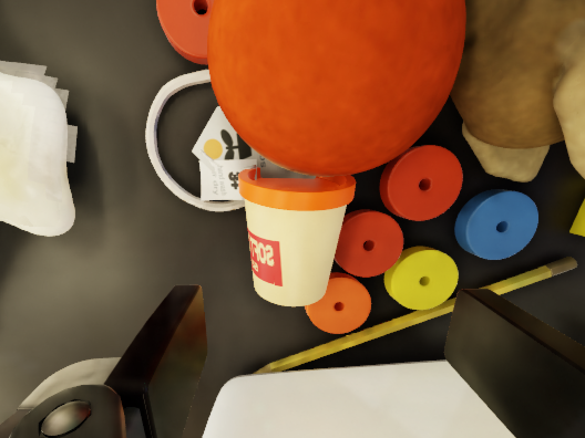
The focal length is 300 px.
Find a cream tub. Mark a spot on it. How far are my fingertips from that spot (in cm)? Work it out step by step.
Where the fingertips would meet: pixel (324, 306), depth ≈ 8.7 cm
Cream tub: pixel (284, 240), depth ≈ 12.2 cm
Ahead = object depth - fingertip depth = 12.2 - 8.7 = 3.5 cm
Right of the fingertips ≈ -1.0 cm
Down from the fingertips ≈ -2.1 cm
Straight-line distance = √(ahead² + right² + down²) = √(3.5² + (-1.0)² + (-2.1)²) = 4.2 cm
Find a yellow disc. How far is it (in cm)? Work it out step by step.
Pixel: (431, 285)
Edges: (400, 303), (443, 253)
Size in pixels = √((443 - 400)² + (303 - 253)²) = 66 px
Physical size ≈ 3.4 cm
Depth = focal length · physical size / size in pixels = 300 · 3.4 / 66 = 15.5 cm
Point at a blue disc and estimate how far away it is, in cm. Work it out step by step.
Pixel: (516, 215)
Edges: (496, 189), (496, 259)
Size in pixels = 259 - 189 = 70 px
Physical size ≈ 3.6 cm
Depth = focal length · physical size / size in pixels = 300 · 3.6 / 70 = 15.4 cm
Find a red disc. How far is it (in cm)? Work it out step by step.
Pixel: (424, 190)
Edges: (421, 146), (421, 221)
Size in pixels = 221 - 146 = 75 px
Physical size ≈ 3.5 cm
Depth = focal length · physical size / size in pixels = 300 · 3.5 / 75 = 14.0 cm
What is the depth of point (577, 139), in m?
0.097
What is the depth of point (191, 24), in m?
0.123
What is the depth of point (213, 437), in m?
0.144
